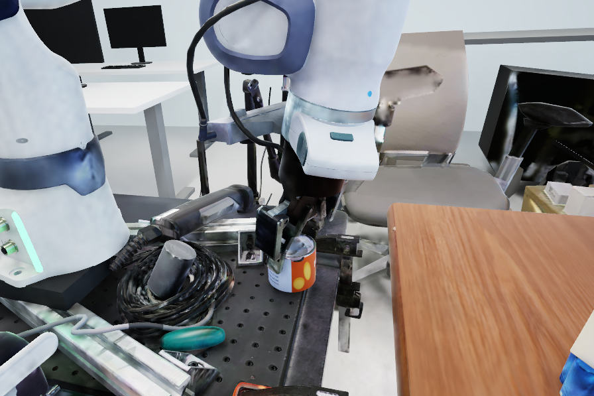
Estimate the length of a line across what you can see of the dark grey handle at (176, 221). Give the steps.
True size ≈ 4.3 cm
Edge pixels: (171, 209), (184, 236)
Size in the image = √((184 − 171)² + (236 − 209)²) = 30 px
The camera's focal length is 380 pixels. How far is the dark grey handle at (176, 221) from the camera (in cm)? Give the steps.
Depth = focal length × true size ÷ size in the image = 380 × 4.3 ÷ 30 = 54.5 cm
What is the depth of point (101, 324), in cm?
40.2
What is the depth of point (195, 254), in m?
0.484
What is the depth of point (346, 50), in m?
0.307
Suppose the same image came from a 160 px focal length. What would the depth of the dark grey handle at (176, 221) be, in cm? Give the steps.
Depth = focal length × true size ÷ size in the image = 160 × 4.3 ÷ 30 = 22.9 cm
